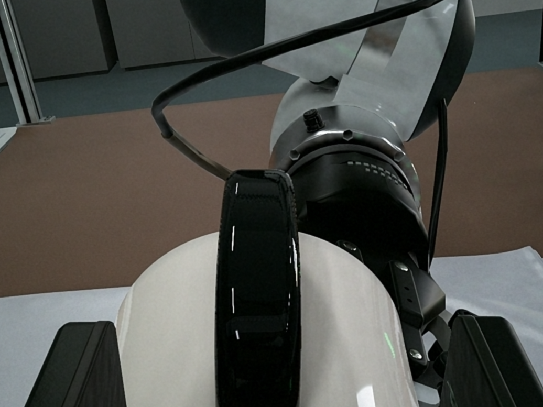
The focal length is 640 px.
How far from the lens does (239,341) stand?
11.9cm

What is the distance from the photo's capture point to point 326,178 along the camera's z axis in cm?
31.0

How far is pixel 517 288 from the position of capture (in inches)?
26.34

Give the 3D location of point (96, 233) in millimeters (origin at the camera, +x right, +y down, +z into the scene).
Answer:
(-247, 43, 910)

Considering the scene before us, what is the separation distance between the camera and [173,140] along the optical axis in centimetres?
29.3

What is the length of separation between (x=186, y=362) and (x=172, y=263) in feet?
0.155

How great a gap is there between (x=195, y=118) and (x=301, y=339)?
4.121 feet

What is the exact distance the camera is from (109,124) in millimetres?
1377

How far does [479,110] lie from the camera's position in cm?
118.8

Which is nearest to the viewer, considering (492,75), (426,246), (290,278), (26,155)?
(290,278)

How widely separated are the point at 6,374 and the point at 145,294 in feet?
1.738

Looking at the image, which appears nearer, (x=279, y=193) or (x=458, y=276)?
(x=279, y=193)

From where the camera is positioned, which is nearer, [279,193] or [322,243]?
[279,193]

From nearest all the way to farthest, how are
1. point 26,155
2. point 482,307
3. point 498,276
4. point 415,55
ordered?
point 415,55, point 482,307, point 498,276, point 26,155

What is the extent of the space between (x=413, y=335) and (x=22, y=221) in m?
0.854

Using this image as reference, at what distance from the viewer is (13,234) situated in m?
0.940

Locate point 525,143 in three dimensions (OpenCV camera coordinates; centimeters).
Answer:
(40.5, -9.5, 102.3)

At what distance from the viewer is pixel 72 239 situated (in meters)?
0.904

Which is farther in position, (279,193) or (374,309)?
(374,309)

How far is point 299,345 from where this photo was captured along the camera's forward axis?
12.1cm

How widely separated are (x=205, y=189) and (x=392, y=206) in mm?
731

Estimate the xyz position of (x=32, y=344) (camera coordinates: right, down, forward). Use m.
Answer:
(-0.254, 0.150, 0.681)

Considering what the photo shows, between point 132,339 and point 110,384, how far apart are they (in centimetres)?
8.4
